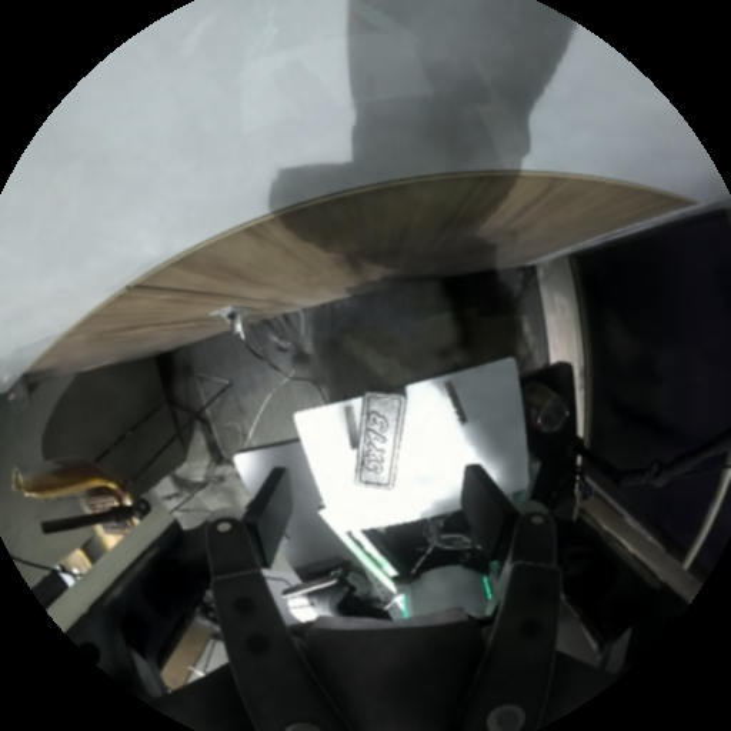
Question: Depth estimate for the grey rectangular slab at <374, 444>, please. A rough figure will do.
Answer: 0.32 meters

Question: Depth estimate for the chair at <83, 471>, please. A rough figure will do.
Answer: 0.41 meters

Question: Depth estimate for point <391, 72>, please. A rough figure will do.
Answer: 0.08 meters

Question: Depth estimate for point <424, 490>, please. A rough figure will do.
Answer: 0.35 meters

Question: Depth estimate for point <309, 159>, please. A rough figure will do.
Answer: 0.16 meters

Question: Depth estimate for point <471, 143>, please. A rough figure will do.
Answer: 0.16 meters

